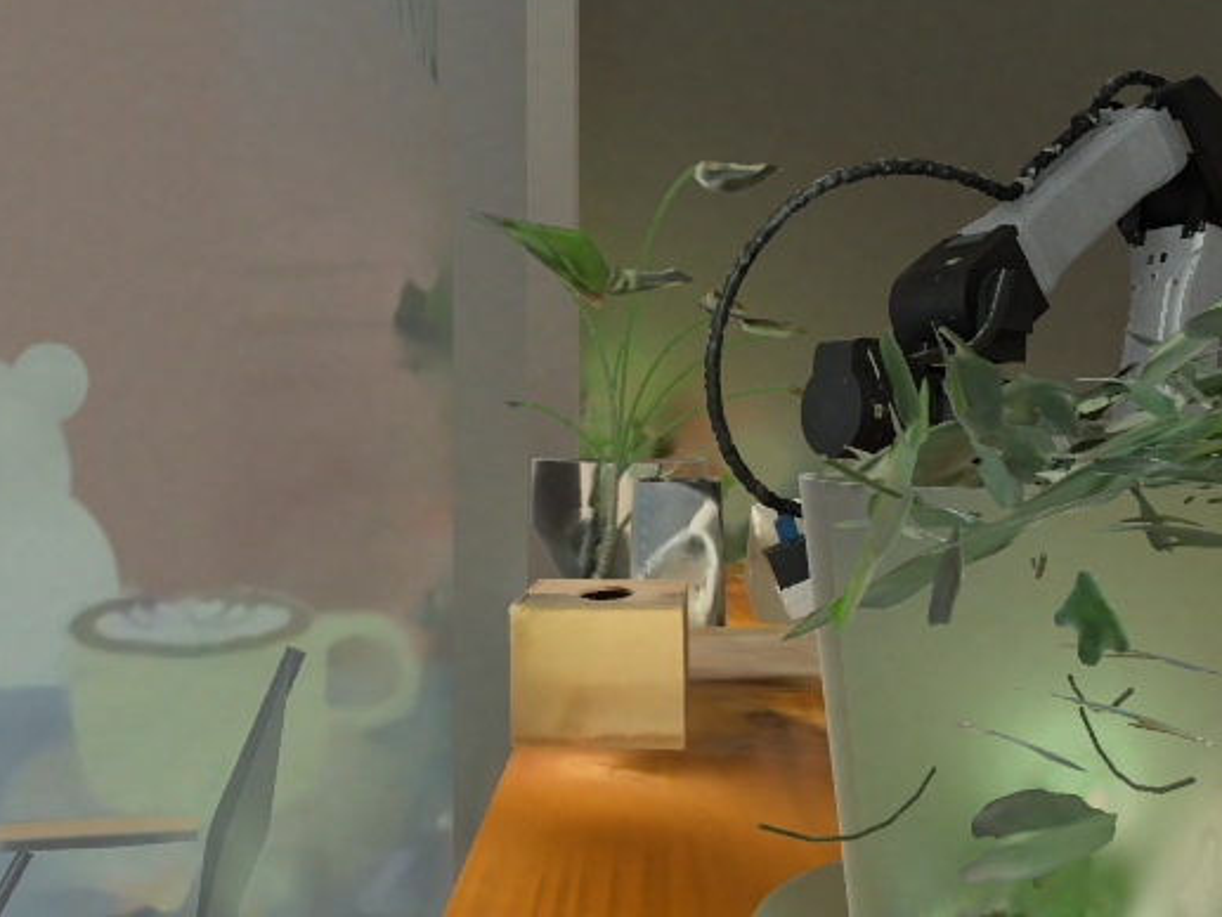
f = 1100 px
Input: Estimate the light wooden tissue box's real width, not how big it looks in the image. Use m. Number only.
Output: 0.114
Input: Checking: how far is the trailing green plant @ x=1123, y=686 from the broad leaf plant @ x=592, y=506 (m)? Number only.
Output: 0.971
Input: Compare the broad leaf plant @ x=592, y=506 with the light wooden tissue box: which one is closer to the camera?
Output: light wooden tissue box
